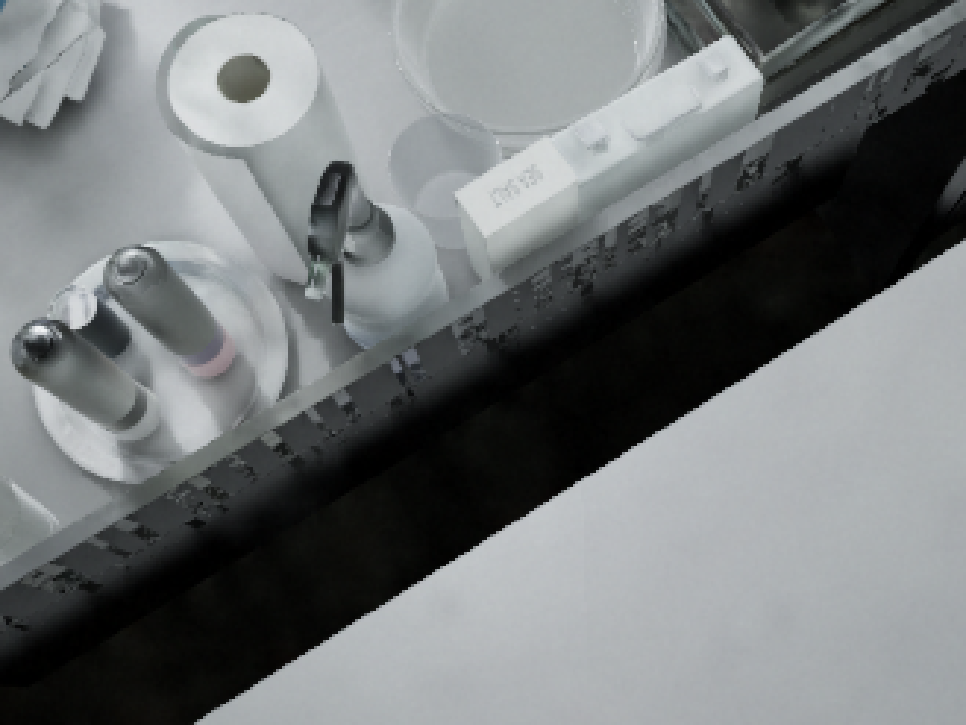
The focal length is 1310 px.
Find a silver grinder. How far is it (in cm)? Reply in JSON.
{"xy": [133, 292], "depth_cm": 99.4}
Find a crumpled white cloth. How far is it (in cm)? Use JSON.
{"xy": [22, 74], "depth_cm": 124.7}
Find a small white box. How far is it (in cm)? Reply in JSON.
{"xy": [532, 189], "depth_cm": 107.1}
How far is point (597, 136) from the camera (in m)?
1.12
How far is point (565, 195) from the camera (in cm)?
108.4
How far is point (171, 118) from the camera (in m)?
1.01
